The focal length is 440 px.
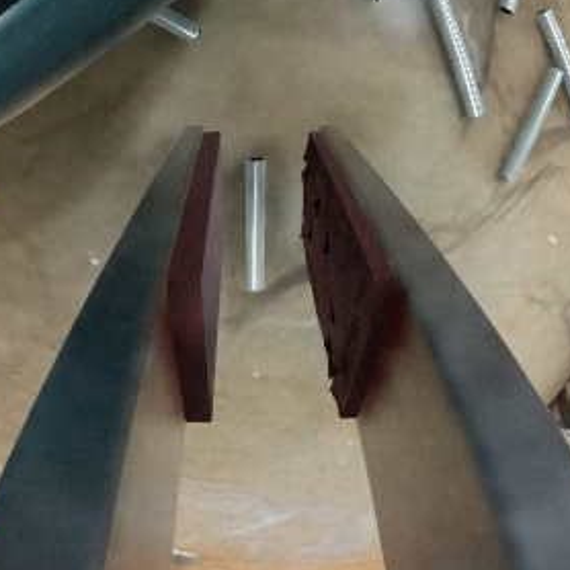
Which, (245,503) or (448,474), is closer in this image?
(448,474)

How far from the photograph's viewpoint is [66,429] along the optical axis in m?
0.023

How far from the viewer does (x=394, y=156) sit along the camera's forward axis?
96 mm

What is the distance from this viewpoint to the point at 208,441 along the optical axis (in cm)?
13.2

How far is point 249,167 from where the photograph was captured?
9.0 cm

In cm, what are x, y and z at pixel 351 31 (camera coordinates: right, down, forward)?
(1.6, -5.3, 8.3)

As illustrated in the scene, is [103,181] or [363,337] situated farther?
[103,181]

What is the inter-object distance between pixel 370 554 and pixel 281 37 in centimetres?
20.4

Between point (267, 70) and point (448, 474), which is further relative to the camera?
point (267, 70)

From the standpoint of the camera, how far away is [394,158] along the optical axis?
0.316ft

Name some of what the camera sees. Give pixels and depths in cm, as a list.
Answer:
- silver tube (253, 214): 9.5 cm

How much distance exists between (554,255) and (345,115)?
2.96 inches

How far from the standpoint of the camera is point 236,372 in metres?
0.120

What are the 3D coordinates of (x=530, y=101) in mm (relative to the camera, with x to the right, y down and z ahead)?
(63, -43, 92)

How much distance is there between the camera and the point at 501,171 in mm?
100

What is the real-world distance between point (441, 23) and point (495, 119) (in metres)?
0.028

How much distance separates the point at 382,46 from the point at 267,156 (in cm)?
3.6

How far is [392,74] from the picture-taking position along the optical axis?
88mm
